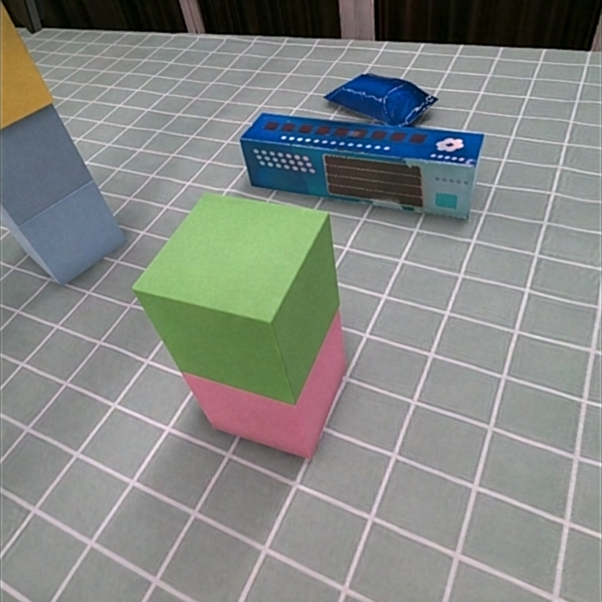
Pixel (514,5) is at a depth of 88.4 cm.
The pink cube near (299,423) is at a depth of 27.2 cm.
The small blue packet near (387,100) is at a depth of 51.8 cm.
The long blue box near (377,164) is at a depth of 41.8 cm.
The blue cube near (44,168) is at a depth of 38.4 cm.
